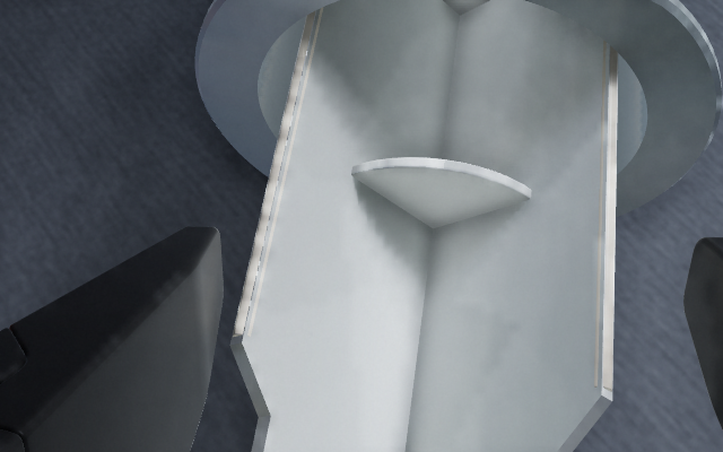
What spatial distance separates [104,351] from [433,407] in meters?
0.06

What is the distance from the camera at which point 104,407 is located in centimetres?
7.2

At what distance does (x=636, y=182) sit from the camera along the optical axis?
152 mm

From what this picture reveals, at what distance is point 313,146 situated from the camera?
119 millimetres

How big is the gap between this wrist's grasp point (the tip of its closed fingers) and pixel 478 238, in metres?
0.02

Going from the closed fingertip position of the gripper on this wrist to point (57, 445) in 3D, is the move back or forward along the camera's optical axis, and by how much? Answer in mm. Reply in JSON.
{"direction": "back", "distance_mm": 47}

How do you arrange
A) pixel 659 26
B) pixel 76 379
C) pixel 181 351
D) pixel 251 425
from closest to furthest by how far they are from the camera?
pixel 76 379 < pixel 181 351 < pixel 659 26 < pixel 251 425

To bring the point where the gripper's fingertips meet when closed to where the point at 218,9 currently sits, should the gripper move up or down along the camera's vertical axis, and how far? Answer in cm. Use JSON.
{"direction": "up", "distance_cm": 3.8}

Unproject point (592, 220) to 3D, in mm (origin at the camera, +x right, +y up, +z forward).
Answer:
(30, 1, 112)

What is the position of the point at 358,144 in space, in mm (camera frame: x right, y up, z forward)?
(0, 12, 126)

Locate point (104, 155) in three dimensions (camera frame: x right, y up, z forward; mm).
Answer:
(-55, 15, 185)

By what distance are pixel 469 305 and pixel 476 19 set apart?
55 millimetres

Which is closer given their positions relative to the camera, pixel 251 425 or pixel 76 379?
pixel 76 379

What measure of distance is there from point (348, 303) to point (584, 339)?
3.1 cm

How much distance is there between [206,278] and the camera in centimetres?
9.9

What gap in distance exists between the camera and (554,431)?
0.10 metres

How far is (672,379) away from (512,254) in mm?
63

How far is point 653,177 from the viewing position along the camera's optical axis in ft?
0.49

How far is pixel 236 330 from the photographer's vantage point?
4.10 inches

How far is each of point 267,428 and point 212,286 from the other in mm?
18

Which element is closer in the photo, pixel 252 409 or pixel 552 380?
pixel 552 380

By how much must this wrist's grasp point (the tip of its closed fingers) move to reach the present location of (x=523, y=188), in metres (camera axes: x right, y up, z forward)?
(0.011, 0.011, 0.011)

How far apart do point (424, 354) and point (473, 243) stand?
18 millimetres

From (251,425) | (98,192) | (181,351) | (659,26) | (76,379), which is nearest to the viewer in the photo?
(76,379)

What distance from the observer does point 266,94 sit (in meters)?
0.16

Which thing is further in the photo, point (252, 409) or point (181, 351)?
point (252, 409)

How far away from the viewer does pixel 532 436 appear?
105 mm
